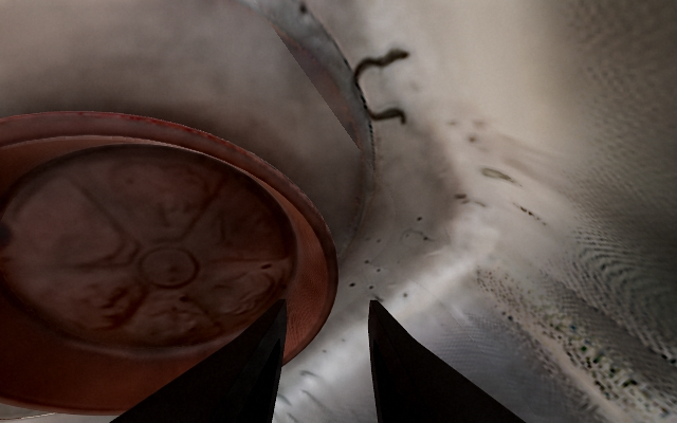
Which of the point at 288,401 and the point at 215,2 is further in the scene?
the point at 288,401

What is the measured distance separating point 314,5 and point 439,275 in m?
0.150

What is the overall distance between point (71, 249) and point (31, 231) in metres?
0.013

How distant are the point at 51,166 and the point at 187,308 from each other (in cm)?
8.0

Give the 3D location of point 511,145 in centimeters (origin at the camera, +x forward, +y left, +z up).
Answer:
(10.5, -6.5, 2.5)

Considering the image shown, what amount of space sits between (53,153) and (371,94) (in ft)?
0.356

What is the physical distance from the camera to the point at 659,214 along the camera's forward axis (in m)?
0.075

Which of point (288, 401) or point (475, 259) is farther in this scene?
point (288, 401)

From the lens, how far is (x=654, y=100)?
0.057 metres

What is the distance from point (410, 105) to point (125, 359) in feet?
0.591

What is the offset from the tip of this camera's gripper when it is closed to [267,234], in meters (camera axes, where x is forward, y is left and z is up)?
(0.016, 0.029, 0.030)

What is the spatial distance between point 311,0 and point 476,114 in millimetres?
71

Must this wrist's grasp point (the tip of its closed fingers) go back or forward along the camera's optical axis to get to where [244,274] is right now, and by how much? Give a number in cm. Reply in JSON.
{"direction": "forward", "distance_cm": 2.4}

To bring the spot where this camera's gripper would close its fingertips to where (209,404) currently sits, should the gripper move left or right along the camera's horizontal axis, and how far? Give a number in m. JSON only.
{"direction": "left", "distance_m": 0.019}

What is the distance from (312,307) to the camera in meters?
0.137

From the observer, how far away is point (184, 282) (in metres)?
0.130

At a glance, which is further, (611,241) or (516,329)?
(516,329)

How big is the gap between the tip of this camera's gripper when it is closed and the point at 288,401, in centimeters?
11.2

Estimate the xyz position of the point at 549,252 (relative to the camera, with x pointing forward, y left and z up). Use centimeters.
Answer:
(12.5, -9.5, -1.8)

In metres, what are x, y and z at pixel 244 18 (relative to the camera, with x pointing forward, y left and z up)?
(0.089, 0.030, 0.062)

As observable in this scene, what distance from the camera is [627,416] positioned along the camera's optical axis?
0.103 meters

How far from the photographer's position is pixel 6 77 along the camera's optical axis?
81 mm

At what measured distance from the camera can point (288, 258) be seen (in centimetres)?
14.1

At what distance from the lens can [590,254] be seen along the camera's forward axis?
0.354 feet

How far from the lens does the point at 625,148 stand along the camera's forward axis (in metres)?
0.069

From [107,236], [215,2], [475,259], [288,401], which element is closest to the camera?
[215,2]

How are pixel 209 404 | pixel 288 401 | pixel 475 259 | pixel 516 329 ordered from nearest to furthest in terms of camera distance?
pixel 209 404 < pixel 516 329 < pixel 475 259 < pixel 288 401
